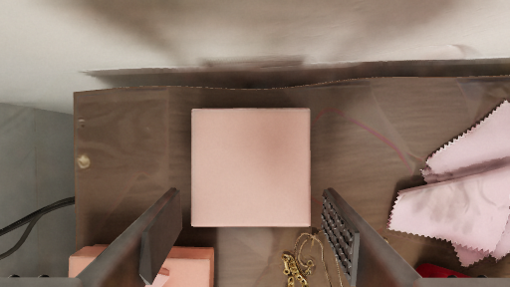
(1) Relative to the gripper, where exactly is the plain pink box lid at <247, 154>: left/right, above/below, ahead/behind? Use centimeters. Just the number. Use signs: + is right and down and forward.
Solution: (-0.3, -3.0, +1.3)
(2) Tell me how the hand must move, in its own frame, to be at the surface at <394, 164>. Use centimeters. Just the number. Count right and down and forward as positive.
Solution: (+10.5, -1.5, +4.2)
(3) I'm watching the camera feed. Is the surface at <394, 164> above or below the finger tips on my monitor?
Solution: above
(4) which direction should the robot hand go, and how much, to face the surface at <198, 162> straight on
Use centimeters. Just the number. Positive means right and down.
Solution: (-3.3, -2.5)
